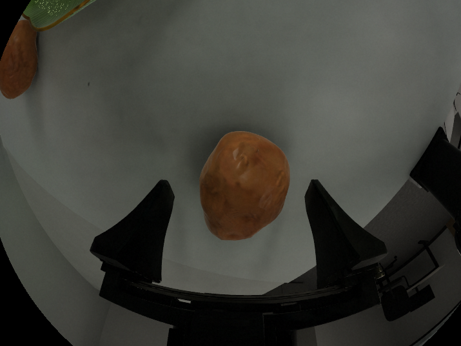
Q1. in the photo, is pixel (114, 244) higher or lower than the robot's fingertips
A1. Pixel (114, 244) is lower in the photo.

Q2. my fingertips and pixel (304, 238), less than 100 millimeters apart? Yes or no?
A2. No.

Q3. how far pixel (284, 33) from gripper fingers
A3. 116 millimeters in a straight line.

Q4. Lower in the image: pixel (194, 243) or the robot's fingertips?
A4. Pixel (194, 243) is lower in the image.

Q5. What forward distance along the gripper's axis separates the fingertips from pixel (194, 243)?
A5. Approximately 15 millimeters.

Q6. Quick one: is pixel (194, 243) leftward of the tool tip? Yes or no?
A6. Yes.

